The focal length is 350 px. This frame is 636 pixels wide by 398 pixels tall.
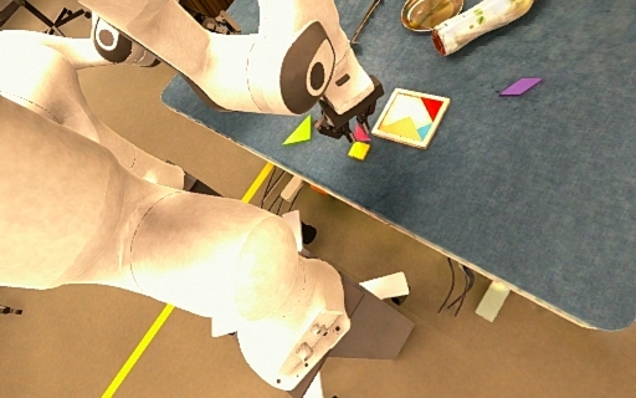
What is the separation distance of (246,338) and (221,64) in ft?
1.352

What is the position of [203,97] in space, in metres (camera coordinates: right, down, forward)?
(-0.153, -0.135, 0.466)

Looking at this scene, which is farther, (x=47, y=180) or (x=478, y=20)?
(x=478, y=20)

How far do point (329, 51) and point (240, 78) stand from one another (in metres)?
0.114

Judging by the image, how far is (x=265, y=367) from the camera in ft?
1.813

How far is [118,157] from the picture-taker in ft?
2.372

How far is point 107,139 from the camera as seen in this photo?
27.63 inches

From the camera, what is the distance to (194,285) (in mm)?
278

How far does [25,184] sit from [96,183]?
0.040m

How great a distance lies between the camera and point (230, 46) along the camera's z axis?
0.426 m

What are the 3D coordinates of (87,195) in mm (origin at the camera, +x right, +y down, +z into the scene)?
(-142, -2, 216)

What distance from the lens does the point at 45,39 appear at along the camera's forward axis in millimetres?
776

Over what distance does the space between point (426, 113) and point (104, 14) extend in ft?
1.885

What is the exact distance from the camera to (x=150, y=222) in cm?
30.8

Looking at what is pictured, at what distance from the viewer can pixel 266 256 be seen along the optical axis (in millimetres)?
280

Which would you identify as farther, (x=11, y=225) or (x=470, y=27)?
(x=470, y=27)

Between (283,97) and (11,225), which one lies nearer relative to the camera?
(11,225)
